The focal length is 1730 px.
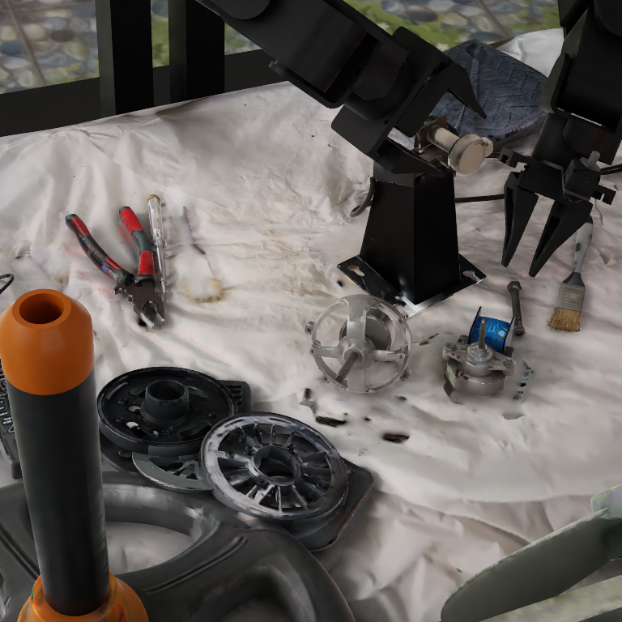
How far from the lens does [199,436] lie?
56.65 inches

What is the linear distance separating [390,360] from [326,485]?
0.420 ft

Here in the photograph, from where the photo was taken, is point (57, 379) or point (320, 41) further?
point (320, 41)

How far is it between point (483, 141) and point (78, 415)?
562mm

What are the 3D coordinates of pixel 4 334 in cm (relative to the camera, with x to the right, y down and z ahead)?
(-17.7, 1.3, 99.5)

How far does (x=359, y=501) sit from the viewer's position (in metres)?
1.398

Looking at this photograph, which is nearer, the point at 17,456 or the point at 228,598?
the point at 228,598

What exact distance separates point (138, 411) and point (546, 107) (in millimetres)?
465

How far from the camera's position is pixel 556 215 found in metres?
1.601

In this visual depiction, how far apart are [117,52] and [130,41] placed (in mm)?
21

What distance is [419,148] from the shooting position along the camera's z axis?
1.522 meters

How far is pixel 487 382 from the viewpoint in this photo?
4.891 ft

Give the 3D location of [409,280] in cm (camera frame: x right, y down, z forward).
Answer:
(9.0, -2.8, 158.0)

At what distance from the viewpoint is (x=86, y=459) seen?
41.80 inches

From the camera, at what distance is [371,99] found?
53.47 inches

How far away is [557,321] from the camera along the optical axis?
1.573 m

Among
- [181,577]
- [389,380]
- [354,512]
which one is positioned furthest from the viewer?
[389,380]
